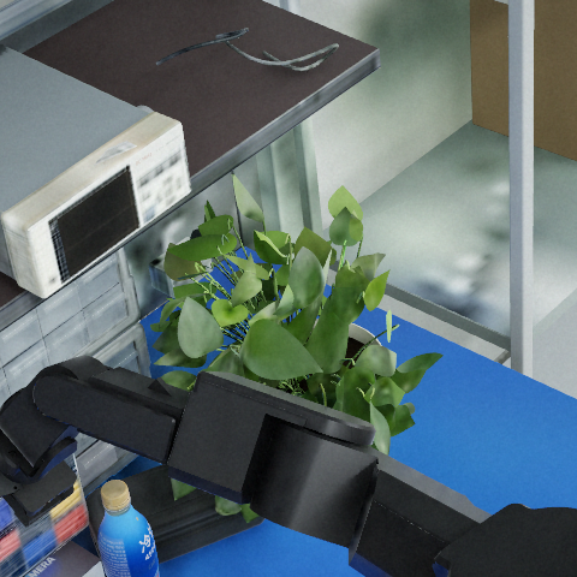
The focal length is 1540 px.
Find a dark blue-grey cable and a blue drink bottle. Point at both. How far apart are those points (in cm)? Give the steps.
Dark blue-grey cable: pixel (233, 35), depth ≈ 165.5 cm
Blue drink bottle: pixel (126, 554), depth ≈ 161.7 cm
Difference across the image ≈ 56.4 cm
Depth difference = 165.5 - 161.7 = 3.8 cm
Total distance = √(difference across the image² + depth difference²) = √(56.4² + 3.8²) = 56.5 cm
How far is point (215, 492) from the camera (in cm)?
140.1
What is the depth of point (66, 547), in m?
1.76
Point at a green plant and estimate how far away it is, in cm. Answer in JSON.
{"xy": [290, 362], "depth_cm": 168.2}
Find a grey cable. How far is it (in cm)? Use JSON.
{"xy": [275, 61], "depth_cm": 169.3}
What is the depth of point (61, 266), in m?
1.45
